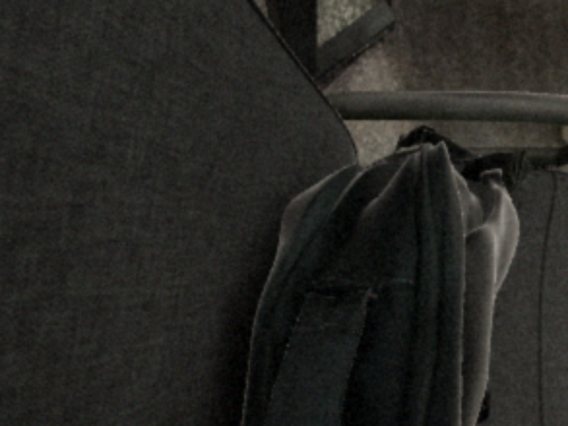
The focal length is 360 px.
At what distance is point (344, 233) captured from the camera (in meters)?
0.20

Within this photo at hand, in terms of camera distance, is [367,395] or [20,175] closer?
[20,175]

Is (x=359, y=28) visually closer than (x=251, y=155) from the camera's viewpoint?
No

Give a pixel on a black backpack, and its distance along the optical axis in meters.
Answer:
(363,281), 0.161 meters

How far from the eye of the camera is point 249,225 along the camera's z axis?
0.752ft

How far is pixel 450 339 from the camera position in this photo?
144mm

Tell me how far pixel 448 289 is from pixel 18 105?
0.550ft

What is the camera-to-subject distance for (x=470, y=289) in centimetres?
16.7

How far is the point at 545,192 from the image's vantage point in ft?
1.59

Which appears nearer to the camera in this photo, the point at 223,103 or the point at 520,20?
the point at 223,103

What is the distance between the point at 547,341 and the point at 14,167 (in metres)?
0.65

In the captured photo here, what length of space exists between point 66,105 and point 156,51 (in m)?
0.05

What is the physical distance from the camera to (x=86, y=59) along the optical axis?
13.5 cm

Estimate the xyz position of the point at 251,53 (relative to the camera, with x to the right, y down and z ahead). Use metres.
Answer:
(-0.016, -0.091, 0.215)

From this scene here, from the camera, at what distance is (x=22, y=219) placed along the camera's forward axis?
0.400 feet

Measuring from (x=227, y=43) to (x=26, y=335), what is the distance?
158mm

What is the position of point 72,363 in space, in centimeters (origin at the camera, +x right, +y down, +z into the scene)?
(-7.6, 5.6, 13.7)

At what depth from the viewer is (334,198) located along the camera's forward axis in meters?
0.21
